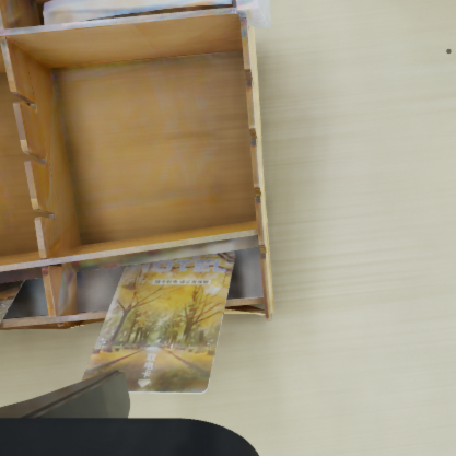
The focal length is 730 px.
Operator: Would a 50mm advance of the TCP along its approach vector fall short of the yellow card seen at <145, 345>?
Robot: Yes.
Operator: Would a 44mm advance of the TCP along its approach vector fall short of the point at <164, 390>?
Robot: Yes.
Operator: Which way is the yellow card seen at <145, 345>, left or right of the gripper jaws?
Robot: left
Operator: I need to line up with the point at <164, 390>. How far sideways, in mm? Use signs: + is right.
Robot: -56
